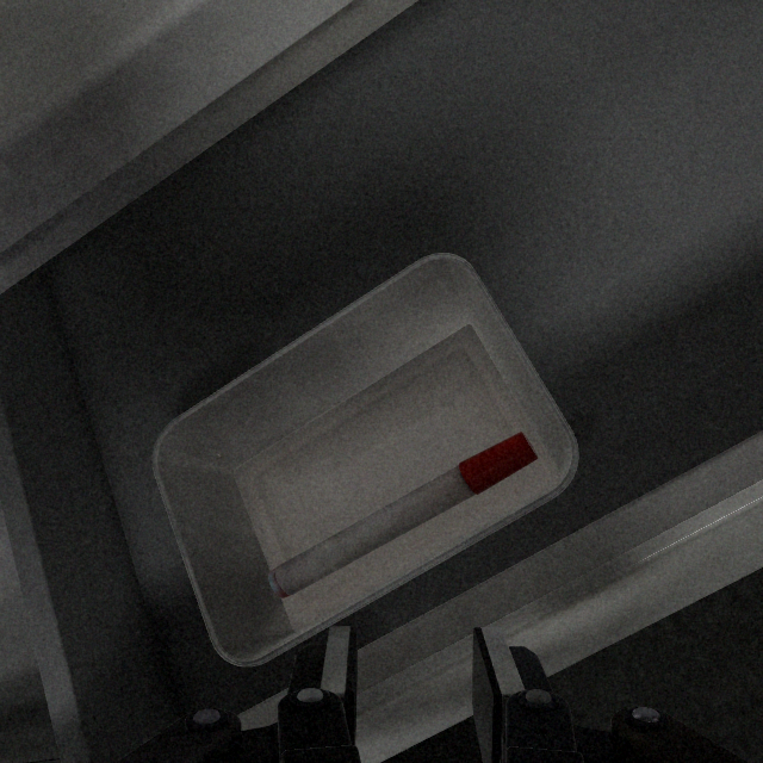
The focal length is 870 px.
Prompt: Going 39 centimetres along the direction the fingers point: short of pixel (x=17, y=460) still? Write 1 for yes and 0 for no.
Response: 0

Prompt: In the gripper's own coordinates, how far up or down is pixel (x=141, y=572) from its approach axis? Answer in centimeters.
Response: 5.4 down

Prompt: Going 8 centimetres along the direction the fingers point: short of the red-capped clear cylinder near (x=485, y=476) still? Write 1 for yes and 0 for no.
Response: 1

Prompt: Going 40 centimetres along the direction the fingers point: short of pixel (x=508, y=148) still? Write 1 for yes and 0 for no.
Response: 0

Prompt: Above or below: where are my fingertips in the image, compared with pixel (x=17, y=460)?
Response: below

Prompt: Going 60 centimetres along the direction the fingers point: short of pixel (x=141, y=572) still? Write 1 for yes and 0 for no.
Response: 0

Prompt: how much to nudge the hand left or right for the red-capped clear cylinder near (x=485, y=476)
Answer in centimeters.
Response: 3.6 to the right

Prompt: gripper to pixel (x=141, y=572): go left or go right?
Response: left

